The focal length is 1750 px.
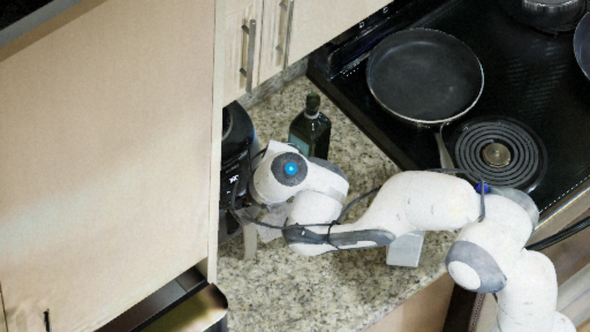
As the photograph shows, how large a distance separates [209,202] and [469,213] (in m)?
0.655

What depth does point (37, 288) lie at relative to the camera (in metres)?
2.522

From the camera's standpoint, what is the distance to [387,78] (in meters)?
4.074

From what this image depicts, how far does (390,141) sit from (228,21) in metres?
0.933

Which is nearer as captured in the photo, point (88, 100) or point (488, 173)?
point (88, 100)

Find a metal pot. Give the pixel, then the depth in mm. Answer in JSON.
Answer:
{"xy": [550, 16], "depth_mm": 4150}

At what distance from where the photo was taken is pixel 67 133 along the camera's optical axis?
2284 mm

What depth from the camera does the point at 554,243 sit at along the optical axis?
12.981 ft

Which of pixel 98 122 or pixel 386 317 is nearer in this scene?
pixel 98 122

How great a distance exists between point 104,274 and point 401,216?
0.776 metres

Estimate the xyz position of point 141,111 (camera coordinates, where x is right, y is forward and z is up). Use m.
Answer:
(-0.209, 2.374, 0.074)

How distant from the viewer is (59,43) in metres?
2.129

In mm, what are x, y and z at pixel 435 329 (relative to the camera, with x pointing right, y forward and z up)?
(341, 4250, -397)

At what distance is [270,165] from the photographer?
336.4cm

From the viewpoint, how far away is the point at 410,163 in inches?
156.13

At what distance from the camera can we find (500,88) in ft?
13.440

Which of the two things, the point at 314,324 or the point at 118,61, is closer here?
the point at 118,61

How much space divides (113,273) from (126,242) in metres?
0.069

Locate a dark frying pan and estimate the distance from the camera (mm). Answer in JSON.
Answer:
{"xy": [409, 69], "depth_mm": 4093}
